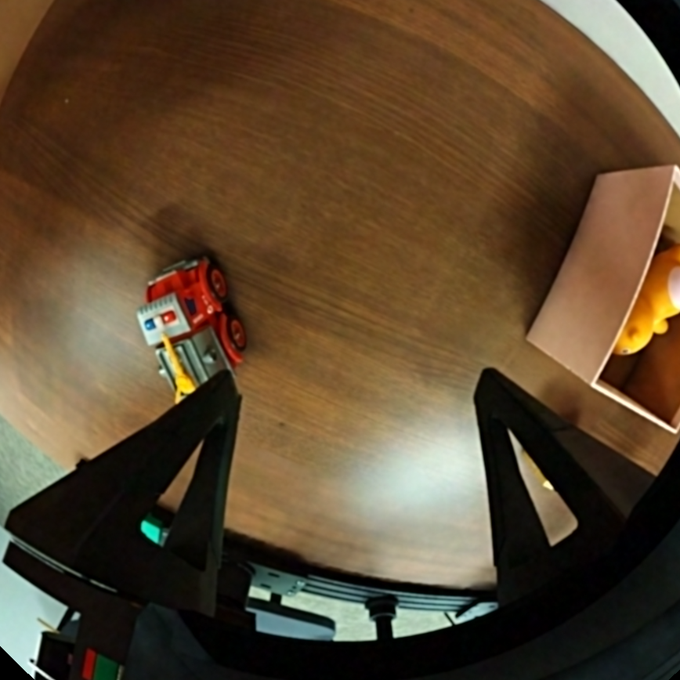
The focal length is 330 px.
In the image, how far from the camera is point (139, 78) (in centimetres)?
19.8

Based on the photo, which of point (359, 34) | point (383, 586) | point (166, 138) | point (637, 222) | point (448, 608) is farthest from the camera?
point (448, 608)

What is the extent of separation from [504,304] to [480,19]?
0.897 ft

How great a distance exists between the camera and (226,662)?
0.012 metres

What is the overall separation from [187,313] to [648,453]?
0.637m

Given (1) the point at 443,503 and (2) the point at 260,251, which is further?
(1) the point at 443,503

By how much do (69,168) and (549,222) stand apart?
0.469 m

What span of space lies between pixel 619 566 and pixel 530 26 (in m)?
0.387

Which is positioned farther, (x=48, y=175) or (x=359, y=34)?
(x=48, y=175)

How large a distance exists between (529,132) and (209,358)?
32.0 centimetres

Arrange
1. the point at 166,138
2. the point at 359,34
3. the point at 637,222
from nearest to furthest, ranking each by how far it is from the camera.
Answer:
the point at 637,222 → the point at 359,34 → the point at 166,138

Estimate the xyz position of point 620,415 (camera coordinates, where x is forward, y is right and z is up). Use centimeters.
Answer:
(31.1, 35.7, -10.5)

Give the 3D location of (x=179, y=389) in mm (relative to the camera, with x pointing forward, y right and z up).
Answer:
(215, -114, -36)

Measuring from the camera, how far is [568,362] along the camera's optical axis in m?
0.210

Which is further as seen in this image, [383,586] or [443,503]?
[383,586]

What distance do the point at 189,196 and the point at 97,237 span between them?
0.110 meters

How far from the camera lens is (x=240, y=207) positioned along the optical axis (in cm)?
24.3

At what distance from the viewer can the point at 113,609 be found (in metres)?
0.027

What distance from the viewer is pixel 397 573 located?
395mm

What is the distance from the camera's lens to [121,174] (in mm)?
229

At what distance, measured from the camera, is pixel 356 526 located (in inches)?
14.02

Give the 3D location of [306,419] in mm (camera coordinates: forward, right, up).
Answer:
(304, -31, -75)

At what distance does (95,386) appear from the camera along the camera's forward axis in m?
0.300
